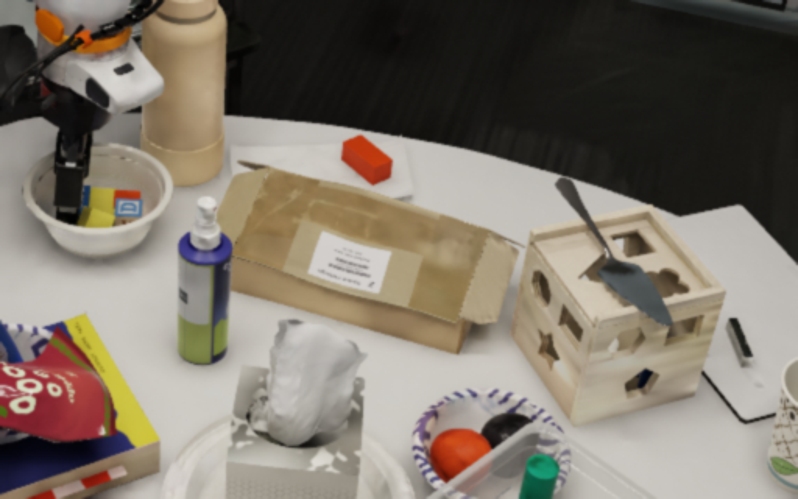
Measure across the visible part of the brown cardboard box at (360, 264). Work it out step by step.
True size ≈ 14.1 cm
Opposite edges: (344, 322), (380, 194)
Size in the image = √((380 - 344)² + (322 - 194)²) = 133 px
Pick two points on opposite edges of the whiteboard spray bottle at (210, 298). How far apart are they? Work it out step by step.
True size ≈ 5.0 cm
Opposite edges: (177, 298), (230, 299)
Size in the image = √((230 - 177)² + (299 - 298)²) = 53 px
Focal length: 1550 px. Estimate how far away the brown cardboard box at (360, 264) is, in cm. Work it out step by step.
Distance = focal length × true size / size in the image = 1550 × 14.1 / 133 = 164.3 cm
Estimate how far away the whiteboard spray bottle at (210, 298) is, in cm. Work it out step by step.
Distance = focal length × true size / size in the image = 1550 × 5.0 / 53 = 146.2 cm
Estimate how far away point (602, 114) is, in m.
3.342
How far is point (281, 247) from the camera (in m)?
1.591
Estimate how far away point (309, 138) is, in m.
1.842
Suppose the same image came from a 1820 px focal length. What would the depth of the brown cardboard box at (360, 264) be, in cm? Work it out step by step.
Distance = focal length × true size / size in the image = 1820 × 14.1 / 133 = 192.9 cm
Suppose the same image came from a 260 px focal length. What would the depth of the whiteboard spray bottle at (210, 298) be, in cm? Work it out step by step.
Distance = focal length × true size / size in the image = 260 × 5.0 / 53 = 24.5 cm
